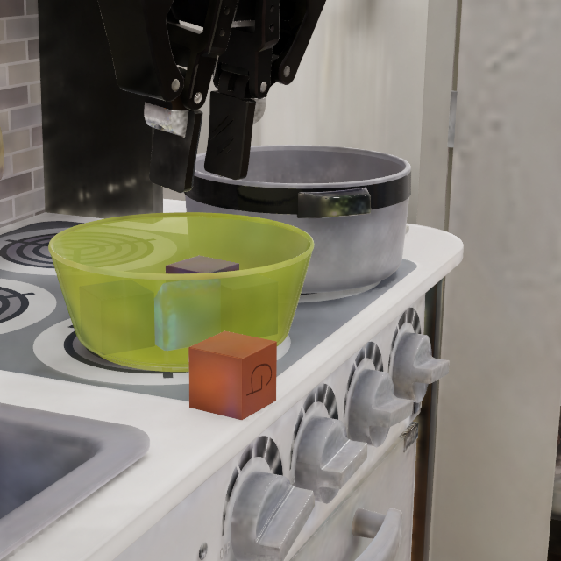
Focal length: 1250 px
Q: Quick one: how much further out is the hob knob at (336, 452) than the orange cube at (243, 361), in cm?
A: 11.4
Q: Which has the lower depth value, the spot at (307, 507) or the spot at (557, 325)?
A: spot at (307, 507)
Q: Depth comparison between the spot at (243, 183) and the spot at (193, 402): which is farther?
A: spot at (243, 183)
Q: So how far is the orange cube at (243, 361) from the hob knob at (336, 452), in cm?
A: 13.1
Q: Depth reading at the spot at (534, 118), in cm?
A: 108.8
